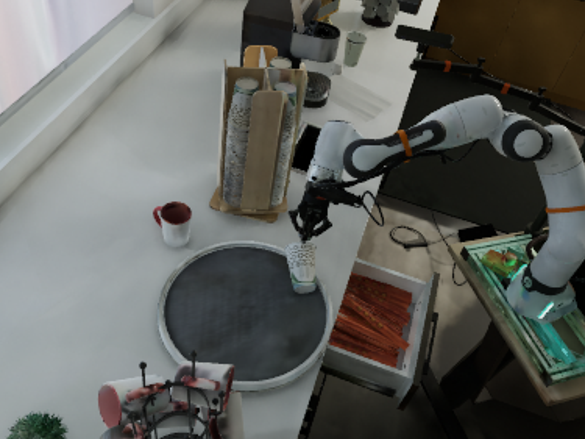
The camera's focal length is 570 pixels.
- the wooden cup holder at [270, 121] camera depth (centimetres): 151
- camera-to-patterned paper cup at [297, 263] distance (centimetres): 155
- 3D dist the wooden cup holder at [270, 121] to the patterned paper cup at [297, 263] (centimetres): 38
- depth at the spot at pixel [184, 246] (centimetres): 166
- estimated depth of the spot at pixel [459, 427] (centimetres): 224
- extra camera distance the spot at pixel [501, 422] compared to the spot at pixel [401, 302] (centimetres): 56
